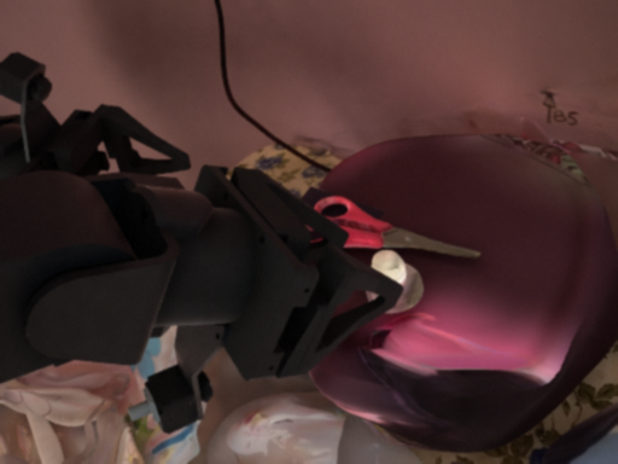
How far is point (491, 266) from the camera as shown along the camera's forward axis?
0.398 m

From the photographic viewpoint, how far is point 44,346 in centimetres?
23.3

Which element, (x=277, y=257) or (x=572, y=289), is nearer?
(x=277, y=257)

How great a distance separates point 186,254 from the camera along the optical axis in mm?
267

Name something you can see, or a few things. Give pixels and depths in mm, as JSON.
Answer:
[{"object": "black power cord", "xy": [222, 33], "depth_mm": 606}, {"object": "red handled scissors", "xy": [359, 222], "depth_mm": 430}]

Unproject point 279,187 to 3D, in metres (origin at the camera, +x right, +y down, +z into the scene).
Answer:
(-0.016, -0.024, 0.342)

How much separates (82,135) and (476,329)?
33.6cm

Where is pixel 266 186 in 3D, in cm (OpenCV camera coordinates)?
(-2.3, -2.4, 33.1)

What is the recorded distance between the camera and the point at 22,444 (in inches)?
18.17

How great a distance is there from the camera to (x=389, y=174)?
0.490 meters

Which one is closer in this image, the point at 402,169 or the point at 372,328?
the point at 372,328

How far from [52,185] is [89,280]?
0.175 feet

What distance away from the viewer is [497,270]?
396 millimetres

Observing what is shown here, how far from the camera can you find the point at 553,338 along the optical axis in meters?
0.353

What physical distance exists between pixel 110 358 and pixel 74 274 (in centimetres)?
4.6

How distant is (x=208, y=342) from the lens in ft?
1.028

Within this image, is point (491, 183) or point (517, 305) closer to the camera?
point (517, 305)

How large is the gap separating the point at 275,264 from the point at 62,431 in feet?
0.931
